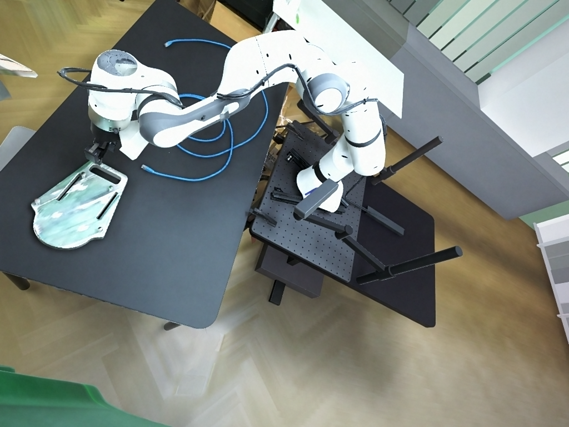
Which is the more distant of the pale green slab at <81, 200> and the blue cable at <148, 168>?
A: the blue cable
B: the pale green slab
A: the blue cable
The spot at <402, 272> vs the spot at <312, 138>: is the first one nearer the camera?
A: Yes
B: No
A: Yes
How far is the pale green slab at <81, 200> from the blue cable at <148, 168>?
A: 9 inches
B: 13 inches
A: 9 inches
